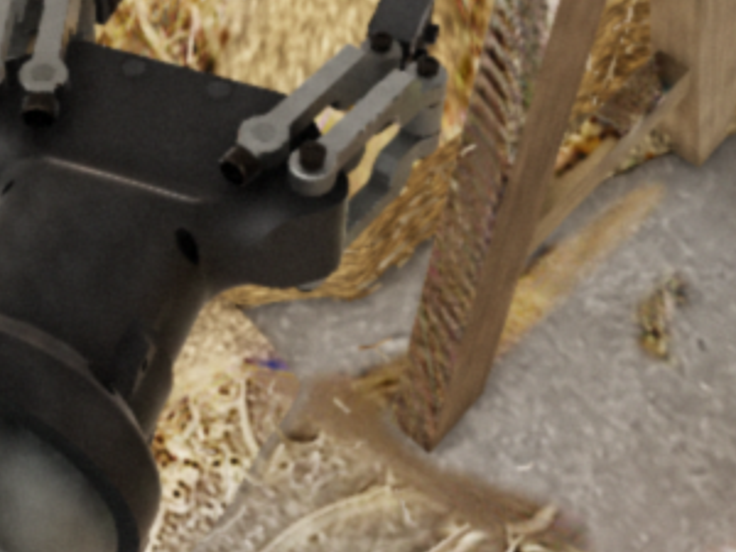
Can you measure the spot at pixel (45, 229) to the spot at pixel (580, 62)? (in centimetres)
46.8 centimetres
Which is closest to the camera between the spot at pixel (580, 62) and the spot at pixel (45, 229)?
The spot at pixel (45, 229)
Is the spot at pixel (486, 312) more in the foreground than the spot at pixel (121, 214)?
No
